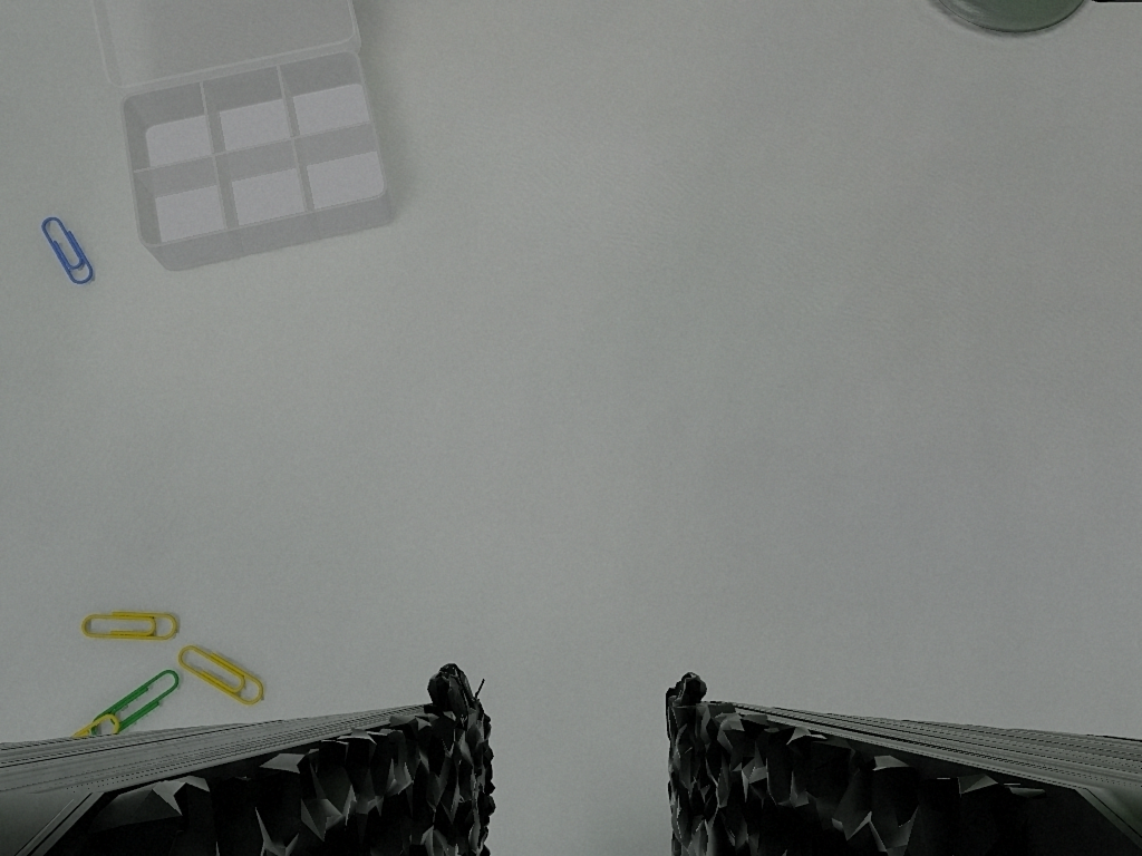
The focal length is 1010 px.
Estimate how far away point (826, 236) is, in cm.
33.7
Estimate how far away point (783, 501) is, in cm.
31.1
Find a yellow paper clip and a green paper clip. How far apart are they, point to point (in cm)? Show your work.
Yellow paper clip: pixel (145, 616), depth ≈ 29.8 cm
Green paper clip: pixel (137, 716), depth ≈ 29.0 cm
Gap in the image plane ≈ 2.7 cm
Depth gap = 29.8 − 29.0 = 0.8 cm
Distance = √(gap in the image plane² + depth gap²) = √(2.7² + 0.8²) = 2.8 cm
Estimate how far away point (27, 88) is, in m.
0.351
